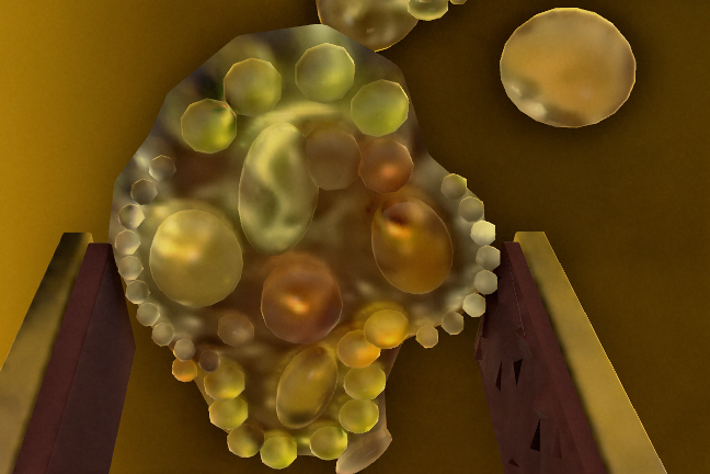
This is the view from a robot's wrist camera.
Query: How big is the sideways gap from the hand to the translucent golden stone at (x=553, y=81), and which way? Report lengths in inches. Digits only. Positive means right.
Result: +1.4
Query: How far away from the viewer does the translucent golden stone at (x=553, y=81) sit? Report lengths in inches. Digits only.
Result: 3.8
